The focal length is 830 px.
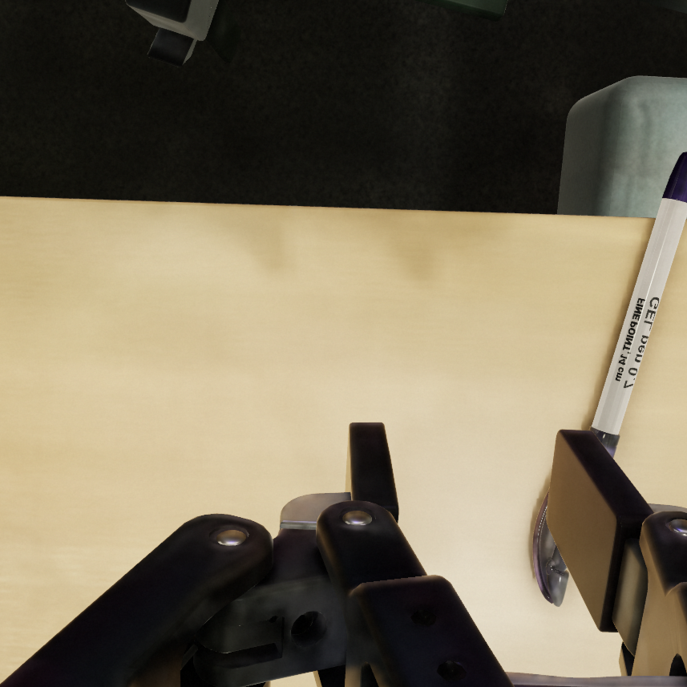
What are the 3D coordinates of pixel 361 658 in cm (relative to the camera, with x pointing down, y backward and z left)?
(3.7, -9.7, -0.2)

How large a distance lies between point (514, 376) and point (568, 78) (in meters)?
0.798

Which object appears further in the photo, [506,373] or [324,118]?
[324,118]

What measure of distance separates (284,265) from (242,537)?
14.9cm

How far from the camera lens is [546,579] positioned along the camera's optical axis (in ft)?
0.869

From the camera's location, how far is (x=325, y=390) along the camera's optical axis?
261 millimetres

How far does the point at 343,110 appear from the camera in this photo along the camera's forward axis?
3.179ft

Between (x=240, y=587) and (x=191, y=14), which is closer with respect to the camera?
(x=240, y=587)

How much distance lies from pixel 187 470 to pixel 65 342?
5.6cm

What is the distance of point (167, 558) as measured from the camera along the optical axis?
0.110 meters

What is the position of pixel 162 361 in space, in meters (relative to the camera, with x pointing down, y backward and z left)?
(0.006, -0.260, 0.057)

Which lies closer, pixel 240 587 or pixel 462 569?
pixel 240 587

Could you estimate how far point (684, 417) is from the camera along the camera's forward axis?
10.34 inches

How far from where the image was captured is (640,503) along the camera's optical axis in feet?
0.451

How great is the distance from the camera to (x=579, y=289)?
25.7 centimetres

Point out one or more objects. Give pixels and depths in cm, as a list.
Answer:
- pen (640, 329): 25.0 cm

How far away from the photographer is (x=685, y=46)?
0.956 m

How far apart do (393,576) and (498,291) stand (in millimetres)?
162
